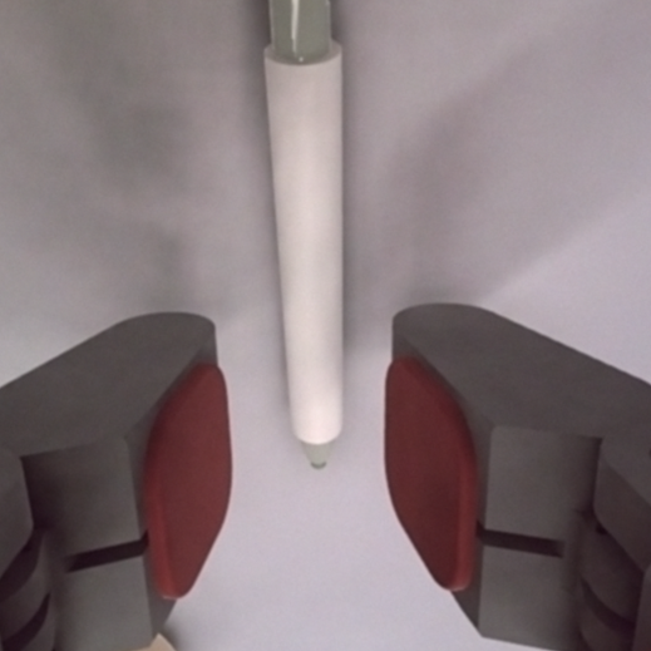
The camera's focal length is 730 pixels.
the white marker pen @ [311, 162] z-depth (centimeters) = 12.3
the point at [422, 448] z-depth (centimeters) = 11.1
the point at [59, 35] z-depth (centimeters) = 11.8
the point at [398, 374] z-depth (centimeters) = 11.8
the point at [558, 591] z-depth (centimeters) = 9.9
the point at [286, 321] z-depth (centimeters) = 15.2
